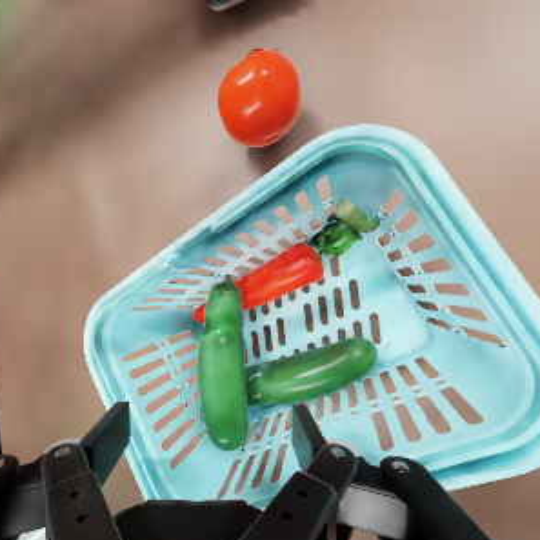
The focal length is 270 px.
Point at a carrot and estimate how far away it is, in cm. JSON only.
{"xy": [302, 266], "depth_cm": 25.9}
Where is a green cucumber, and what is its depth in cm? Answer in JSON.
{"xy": [224, 330], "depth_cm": 27.0}
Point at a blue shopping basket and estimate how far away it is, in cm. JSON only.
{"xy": [539, 408], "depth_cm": 12.7}
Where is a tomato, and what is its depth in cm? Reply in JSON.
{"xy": [257, 84], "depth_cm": 22.9}
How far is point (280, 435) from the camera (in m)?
0.252
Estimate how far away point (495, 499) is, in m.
0.252
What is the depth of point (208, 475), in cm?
23.9
